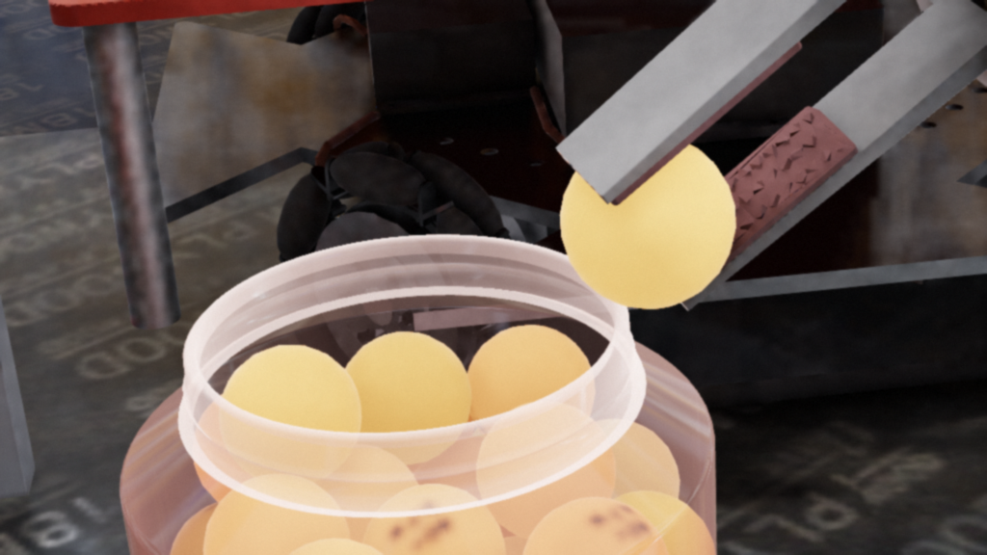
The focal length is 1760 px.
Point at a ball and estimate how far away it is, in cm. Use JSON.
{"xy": [683, 203], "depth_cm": 38.5}
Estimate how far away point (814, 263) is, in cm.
71.1
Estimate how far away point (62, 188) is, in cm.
117.7
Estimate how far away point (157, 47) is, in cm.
147.4
